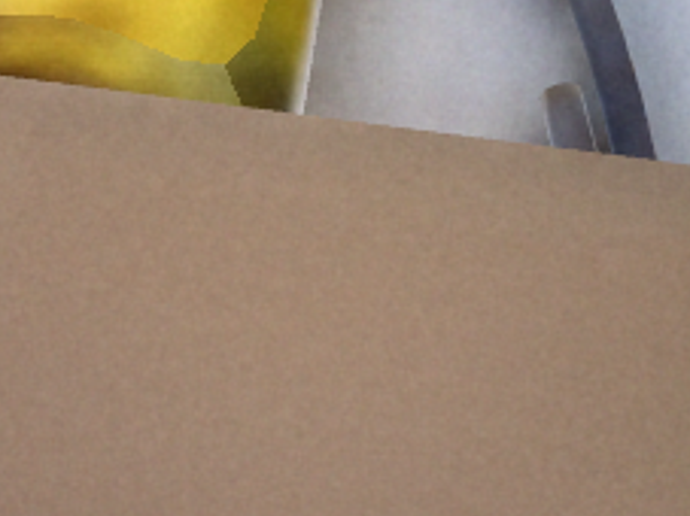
Input: dist point x=311, y=34 to point x=208, y=414?
[A] 10.1 cm [B] 2.6 cm [C] 4.1 cm [D] 6.5 cm
Output: [D]
Input: At what distance from the camera does point x=311, y=34 appear?
[A] 52.2 cm [B] 25.6 cm
Output: [A]
Input: From the camera's point of view, is point x=238, y=40 more than 20 cm away?
[A] Yes [B] No
Output: [A]
